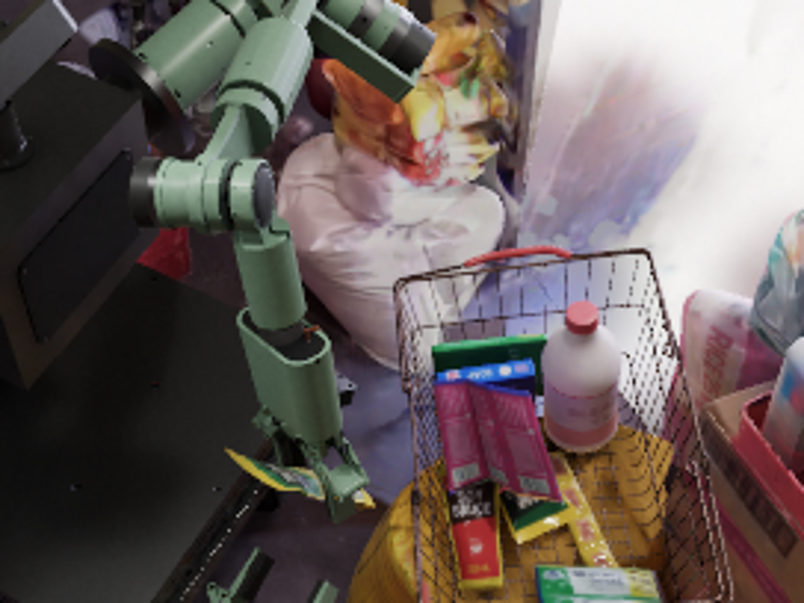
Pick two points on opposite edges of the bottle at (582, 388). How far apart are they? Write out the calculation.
True size: about 8.7 cm
Edge pixels: (544, 388), (620, 388)
Size in pixels = 620 - 544 = 76 px
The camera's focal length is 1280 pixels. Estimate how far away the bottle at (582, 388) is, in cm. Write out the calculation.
Depth = focal length * true size / size in pixels = 1280 * 8.7 / 76 = 146.5 cm
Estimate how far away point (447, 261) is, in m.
2.129
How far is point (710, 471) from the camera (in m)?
1.378
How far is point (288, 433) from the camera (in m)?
1.153
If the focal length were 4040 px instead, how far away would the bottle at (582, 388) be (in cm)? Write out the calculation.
Depth = focal length * true size / size in pixels = 4040 * 8.7 / 76 = 462.5 cm
